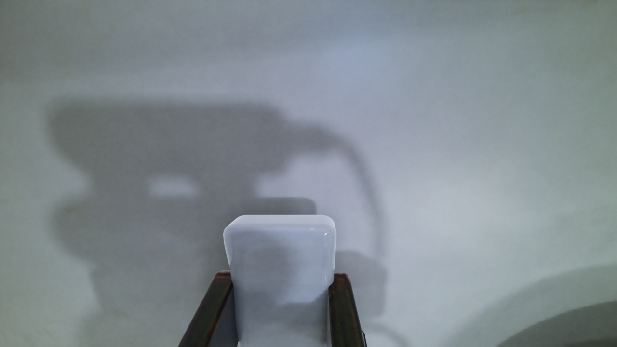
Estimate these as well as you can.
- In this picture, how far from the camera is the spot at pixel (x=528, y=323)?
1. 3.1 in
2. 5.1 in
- 2.
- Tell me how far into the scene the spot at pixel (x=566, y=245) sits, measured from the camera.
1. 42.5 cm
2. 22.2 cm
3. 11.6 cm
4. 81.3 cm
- 3.
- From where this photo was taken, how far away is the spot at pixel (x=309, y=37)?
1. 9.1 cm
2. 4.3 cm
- 1.
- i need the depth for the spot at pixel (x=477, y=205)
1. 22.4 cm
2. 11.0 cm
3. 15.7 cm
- 2.
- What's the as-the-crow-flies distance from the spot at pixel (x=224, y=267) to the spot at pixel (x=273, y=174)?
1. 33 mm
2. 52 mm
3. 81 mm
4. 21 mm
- 2.
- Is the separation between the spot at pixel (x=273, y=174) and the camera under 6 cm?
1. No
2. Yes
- 1.
